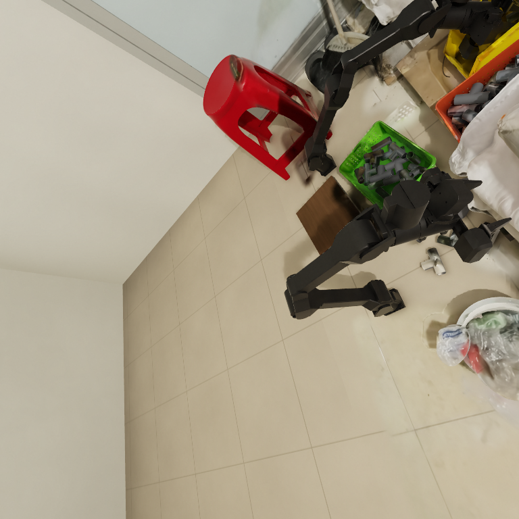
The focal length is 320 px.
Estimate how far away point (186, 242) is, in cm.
205.0
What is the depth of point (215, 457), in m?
1.46
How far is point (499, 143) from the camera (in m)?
0.63
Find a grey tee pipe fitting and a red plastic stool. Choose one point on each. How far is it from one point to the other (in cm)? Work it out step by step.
Grey tee pipe fitting: at (484, 97), depth ≈ 77.8 cm
Red plastic stool: at (233, 88), depth ≈ 109.1 cm
Offset in the image plane ≈ 66.7 cm
Depth offset = 109.1 - 77.8 = 31.3 cm
Total distance = sqrt(offset in the image plane^2 + depth offset^2) = sqrt(66.7^2 + 31.3^2) = 73.7 cm
